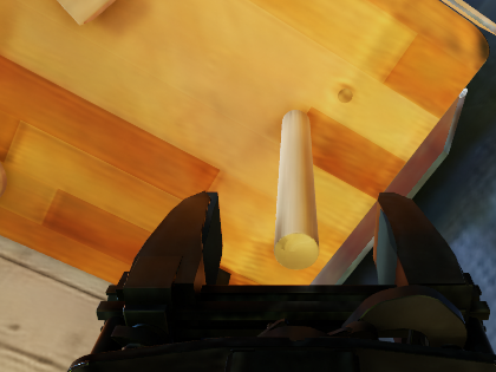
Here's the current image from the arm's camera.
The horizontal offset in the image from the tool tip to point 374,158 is 1.7 inches right.
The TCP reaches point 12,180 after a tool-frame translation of 6.5 inches left, 1.5 inches down and 4.1 inches forward.
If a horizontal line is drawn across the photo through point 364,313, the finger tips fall above it.
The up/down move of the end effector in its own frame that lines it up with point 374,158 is 1.0 inches down.
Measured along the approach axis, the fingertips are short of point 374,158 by 4.2 inches.
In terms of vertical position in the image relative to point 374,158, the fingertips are further down.
